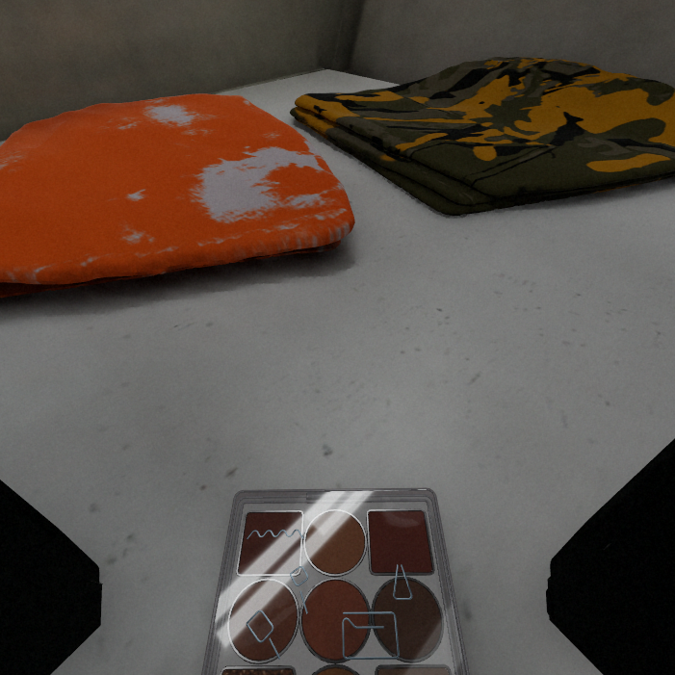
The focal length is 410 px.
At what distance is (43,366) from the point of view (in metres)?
0.180

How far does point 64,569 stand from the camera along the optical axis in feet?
0.242

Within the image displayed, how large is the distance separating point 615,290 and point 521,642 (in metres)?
0.179

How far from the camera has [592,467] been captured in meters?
0.142

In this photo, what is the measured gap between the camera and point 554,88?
39.9 centimetres

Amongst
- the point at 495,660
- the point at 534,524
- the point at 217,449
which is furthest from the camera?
the point at 217,449

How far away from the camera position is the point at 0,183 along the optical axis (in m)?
0.260

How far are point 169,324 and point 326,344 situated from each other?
0.078 metres

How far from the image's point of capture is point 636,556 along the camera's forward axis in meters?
0.062

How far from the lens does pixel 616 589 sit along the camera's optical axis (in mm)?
66

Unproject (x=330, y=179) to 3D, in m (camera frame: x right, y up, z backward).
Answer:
(-0.004, 0.100, -0.257)

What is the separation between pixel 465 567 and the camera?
0.120m

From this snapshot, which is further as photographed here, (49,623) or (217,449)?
(217,449)

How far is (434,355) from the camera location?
18.2 cm

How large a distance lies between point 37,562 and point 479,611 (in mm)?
106

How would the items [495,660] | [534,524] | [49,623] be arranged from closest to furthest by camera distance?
[49,623] → [495,660] → [534,524]

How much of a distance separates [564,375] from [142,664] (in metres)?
0.175

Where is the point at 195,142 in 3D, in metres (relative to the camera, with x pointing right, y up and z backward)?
(-0.111, 0.154, -0.319)

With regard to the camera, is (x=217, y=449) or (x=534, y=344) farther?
(x=534, y=344)

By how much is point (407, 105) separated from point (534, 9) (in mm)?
236

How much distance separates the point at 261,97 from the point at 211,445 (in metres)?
0.484

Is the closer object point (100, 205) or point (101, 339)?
point (101, 339)

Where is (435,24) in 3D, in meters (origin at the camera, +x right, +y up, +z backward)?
(0.136, 0.433, -0.561)
